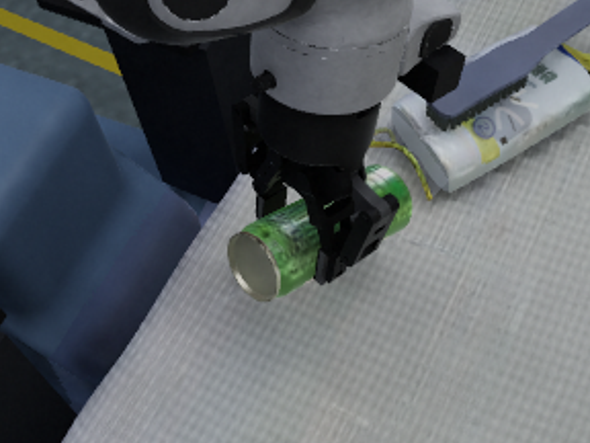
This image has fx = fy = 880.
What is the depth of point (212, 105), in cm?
102.1
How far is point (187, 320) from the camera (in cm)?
76.5
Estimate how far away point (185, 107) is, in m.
1.056
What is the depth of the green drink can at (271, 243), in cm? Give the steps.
True size ≈ 5.5 cm
Endpoints: (259, 219), (294, 289)
Size in pixels = √((294 − 259)² + (289 − 219)²) = 78 px
Depth = focal length × true size / size in pixels = 880 × 5.5 / 78 = 62.1 cm
